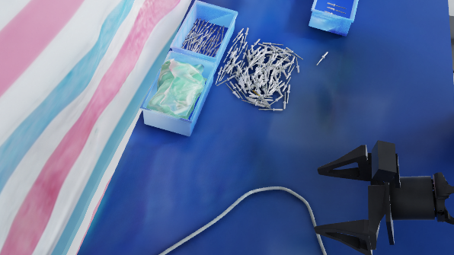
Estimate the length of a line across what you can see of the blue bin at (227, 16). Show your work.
True size ≈ 10.1 cm
Edges: (183, 21), (227, 43)
Apparent size = √((227 − 183)² + (43 − 21)²) = 49 px
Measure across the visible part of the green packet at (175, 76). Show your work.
True size ≈ 7.8 cm
Edges: (159, 76), (202, 77)
Apparent size = √((202 − 159)² + (77 − 76)²) = 43 px
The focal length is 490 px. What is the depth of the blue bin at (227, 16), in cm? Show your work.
Distance = focal length × true size ÷ apparent size = 490 × 10.1 ÷ 49 = 101.0 cm
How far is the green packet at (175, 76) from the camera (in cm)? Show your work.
Distance = focal length × true size ÷ apparent size = 490 × 7.8 ÷ 43 = 88.9 cm
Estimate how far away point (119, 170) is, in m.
0.826
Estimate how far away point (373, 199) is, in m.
0.633
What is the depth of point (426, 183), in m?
0.631
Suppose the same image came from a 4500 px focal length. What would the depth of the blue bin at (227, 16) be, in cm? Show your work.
Distance = focal length × true size ÷ apparent size = 4500 × 10.1 ÷ 49 = 927.6 cm
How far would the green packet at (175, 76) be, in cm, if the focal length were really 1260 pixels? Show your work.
Distance = focal length × true size ÷ apparent size = 1260 × 7.8 ÷ 43 = 228.6 cm
